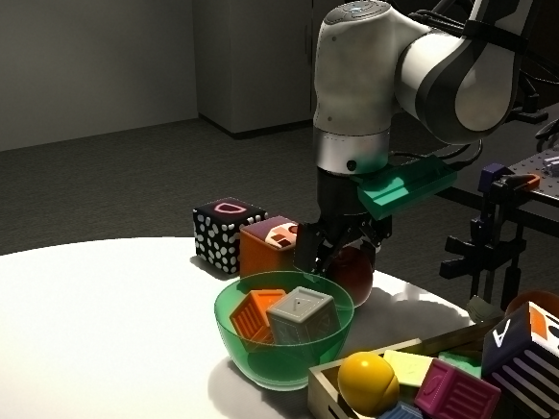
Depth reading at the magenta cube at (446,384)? 66.8 centimeters
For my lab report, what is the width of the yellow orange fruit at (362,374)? 6.1 centimeters
